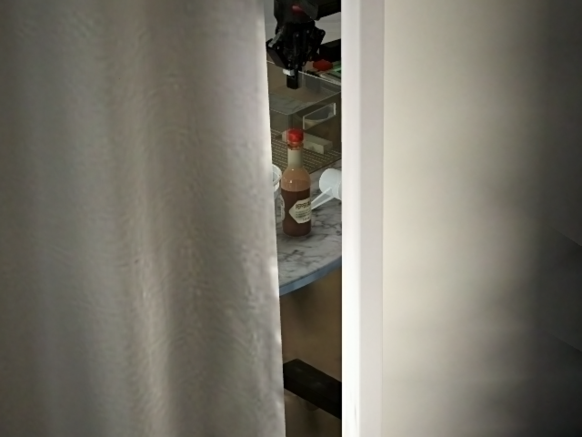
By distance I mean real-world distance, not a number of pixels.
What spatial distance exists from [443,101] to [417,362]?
0.934 feet

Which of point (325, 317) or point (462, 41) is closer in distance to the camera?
point (462, 41)

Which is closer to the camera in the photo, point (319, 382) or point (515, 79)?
point (515, 79)

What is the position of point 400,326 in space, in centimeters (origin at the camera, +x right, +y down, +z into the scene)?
(11.1, 10.9, 228.8)

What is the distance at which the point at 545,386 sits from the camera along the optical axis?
2338mm

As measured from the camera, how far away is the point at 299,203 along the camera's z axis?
3.622 m

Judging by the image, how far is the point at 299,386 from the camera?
4535 mm

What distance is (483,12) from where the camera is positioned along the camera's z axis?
2160mm

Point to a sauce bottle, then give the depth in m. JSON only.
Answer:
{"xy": [295, 188], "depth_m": 3.611}

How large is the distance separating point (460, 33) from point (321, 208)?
1601 mm

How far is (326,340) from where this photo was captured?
16.190 feet

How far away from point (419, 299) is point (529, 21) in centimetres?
30.8

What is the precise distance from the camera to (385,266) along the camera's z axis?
2258 millimetres

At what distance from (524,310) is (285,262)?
129.1 cm

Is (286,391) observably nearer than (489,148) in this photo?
No

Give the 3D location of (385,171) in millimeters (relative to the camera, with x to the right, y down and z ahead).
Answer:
(92, -46, 2216)

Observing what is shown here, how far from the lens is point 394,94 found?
2.183 metres

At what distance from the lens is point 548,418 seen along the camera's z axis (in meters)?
2.354
